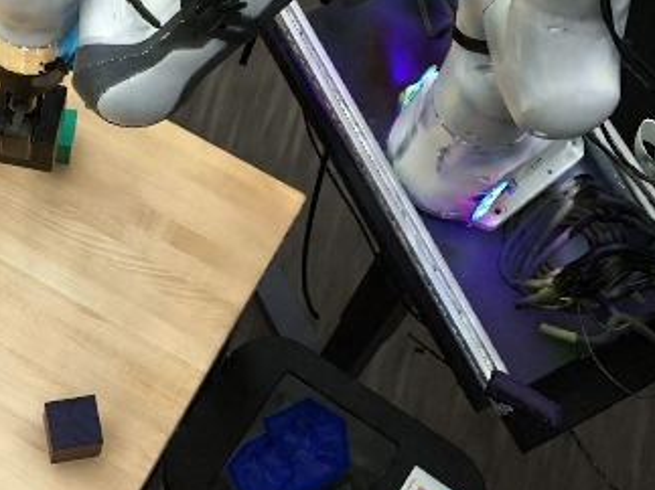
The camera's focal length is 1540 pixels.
depth of the spot at (63, 45):
1.34 m
the dark blue cube at (84, 438) depth:
1.48 m
depth at the spot at (69, 199):
1.63 m
the dark blue cube at (84, 438) → the blue packet at (280, 460) length:
0.66 m
